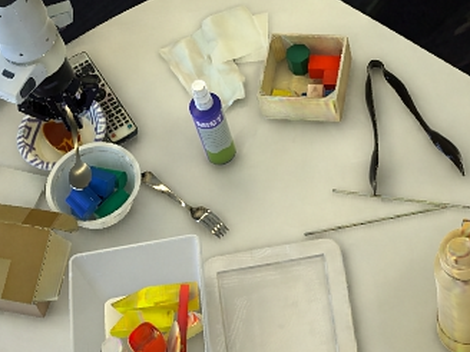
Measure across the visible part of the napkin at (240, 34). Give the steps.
Actual span ≈ 10.7 cm
Opposite edges: (206, 39), (267, 31)
Apparent span = √((267 - 206)² + (39 - 31)²) = 62 px
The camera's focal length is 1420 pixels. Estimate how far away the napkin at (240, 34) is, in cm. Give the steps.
Depth = focal length × actual span / apparent span = 1420 × 10.7 / 62 = 245.1 cm
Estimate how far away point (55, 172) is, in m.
2.28
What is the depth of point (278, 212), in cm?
224.7
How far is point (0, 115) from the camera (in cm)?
244.6
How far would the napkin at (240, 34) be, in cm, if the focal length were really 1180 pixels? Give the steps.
Depth = focal length × actual span / apparent span = 1180 × 10.7 / 62 = 203.6 cm
